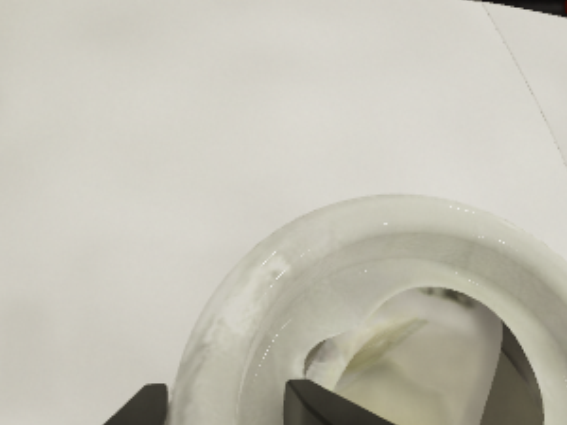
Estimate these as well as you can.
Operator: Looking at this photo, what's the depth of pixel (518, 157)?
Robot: 21.7 inches
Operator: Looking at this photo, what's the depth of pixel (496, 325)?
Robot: 5.6 inches
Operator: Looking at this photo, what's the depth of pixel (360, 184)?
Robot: 19.4 inches
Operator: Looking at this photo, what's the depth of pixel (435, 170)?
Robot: 20.4 inches
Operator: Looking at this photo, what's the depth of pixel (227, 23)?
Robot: 23.4 inches
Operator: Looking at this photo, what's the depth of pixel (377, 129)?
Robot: 21.1 inches
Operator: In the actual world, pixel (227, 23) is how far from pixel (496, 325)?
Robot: 20.3 inches
